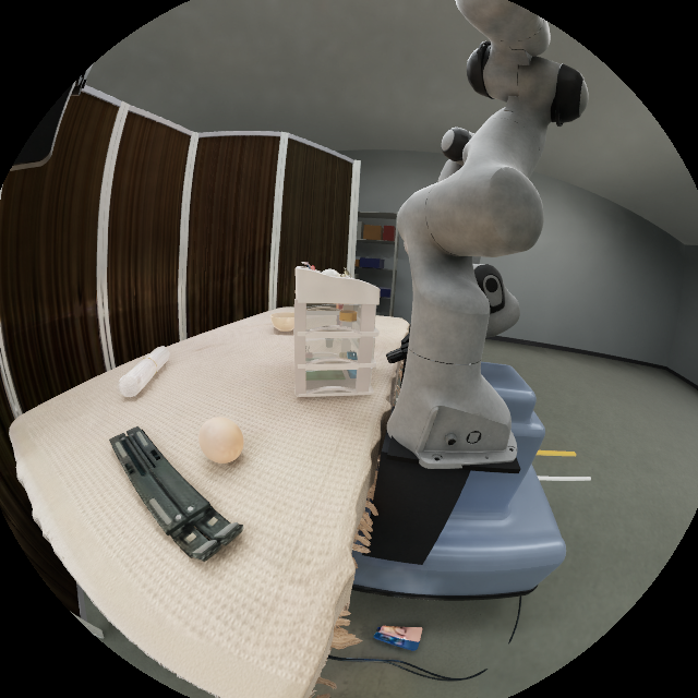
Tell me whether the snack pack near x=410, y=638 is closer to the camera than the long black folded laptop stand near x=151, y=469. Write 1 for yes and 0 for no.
0
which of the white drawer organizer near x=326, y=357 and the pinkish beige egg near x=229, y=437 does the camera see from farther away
the white drawer organizer
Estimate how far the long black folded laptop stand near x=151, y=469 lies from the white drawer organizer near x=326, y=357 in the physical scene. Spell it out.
thirty-five centimetres
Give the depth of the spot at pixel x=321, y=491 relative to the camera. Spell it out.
twenty-eight centimetres
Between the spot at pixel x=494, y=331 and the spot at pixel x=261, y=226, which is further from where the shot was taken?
the spot at pixel x=261, y=226
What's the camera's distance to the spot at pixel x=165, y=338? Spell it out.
one hundred sixteen centimetres
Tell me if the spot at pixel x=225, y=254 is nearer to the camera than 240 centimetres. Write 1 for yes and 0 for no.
1
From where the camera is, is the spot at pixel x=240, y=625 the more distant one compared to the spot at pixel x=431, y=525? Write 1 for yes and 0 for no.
0
